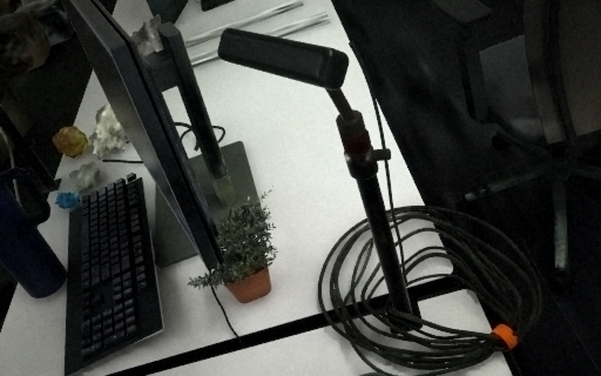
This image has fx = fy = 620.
Q: is the camera less than 200 centimeters away from the spot at 27,287
Answer yes or no.
A: Yes.
Q: How far away does the aluminium rail seen at 278,8 sit from the point where this was shot, in cm? Digits only.
A: 181.7
Q: Let me check the distance from the black keyboard seen at 106,281 to the black monitor seen at 122,79. Answer in cm. Digits only.
A: 49.1
Q: Say how far the spot at 291,319 is from the coiled black cable seen at 512,330. Answer in cm. Digits only.
A: 31.6
Q: How much farther away does the spot at 223,7 sit than the potted green plant seen at 251,267, in cm? Digits only.
A: 102.2
Q: From the camera, how far is the black monitor seen at 122,79, in cm? Digits only.
A: 69.9
